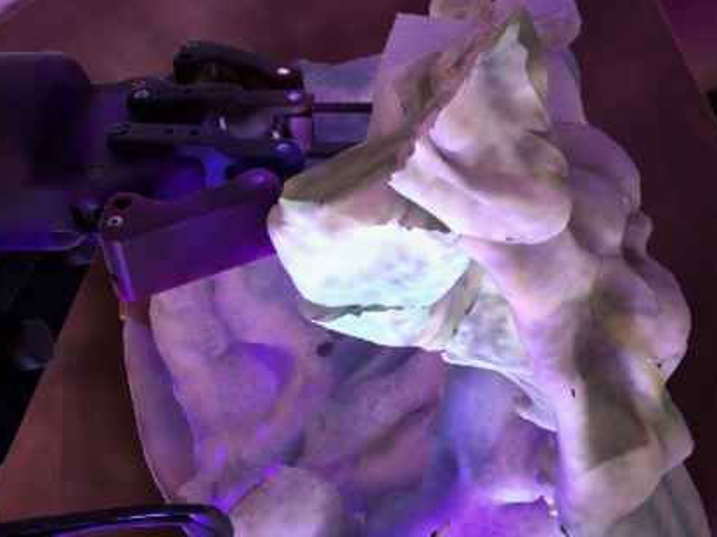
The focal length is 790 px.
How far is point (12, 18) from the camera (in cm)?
87.8
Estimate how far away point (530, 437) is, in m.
0.435
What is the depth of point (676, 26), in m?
1.074
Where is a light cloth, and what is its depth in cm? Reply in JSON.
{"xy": [513, 191], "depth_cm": 19.6}
